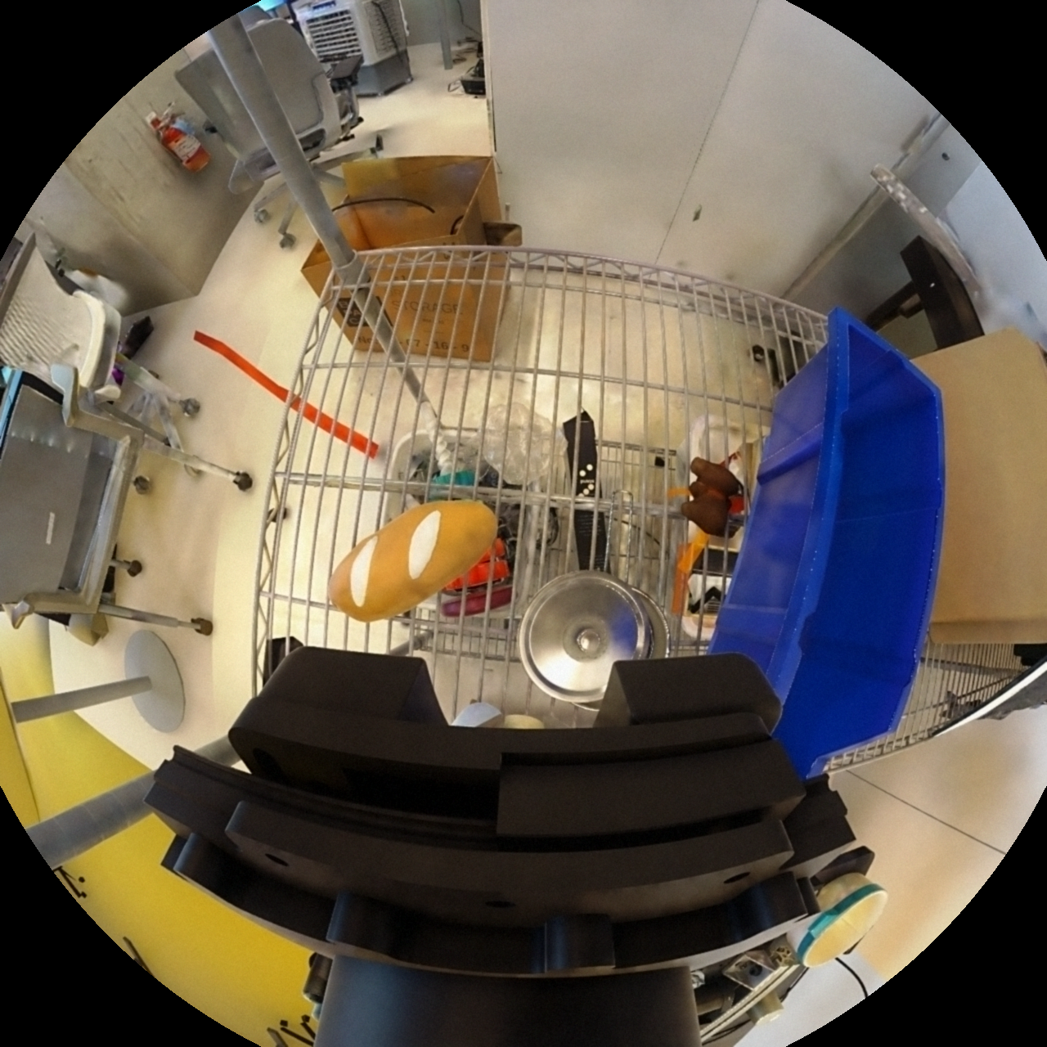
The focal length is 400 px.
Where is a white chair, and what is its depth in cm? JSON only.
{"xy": [106, 344], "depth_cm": 61.1}
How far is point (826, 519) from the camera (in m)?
0.187
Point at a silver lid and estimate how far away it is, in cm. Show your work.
Pixel: (586, 607)
Opposite edges: (531, 681), (631, 587)
Size in pixels = √((631 − 531)² + (681 − 587)²) = 137 px
Actual size ≈ 9.8 cm
Distance = focal length × actual size ÷ size in pixels = 400 × 9.8 ÷ 137 = 28.6 cm
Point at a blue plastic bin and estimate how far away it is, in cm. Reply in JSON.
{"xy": [824, 461], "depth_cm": 19.7}
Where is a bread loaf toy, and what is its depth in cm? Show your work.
Pixel: (380, 580)
Opposite edges: (389, 522), (435, 593)
Size in pixels = √((435 − 389)² + (593 − 522)²) = 85 px
Actual size ≈ 6.1 cm
Distance = focal length × actual size ÷ size in pixels = 400 × 6.1 ÷ 85 = 28.7 cm
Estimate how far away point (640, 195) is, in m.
0.764
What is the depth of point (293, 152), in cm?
19.1
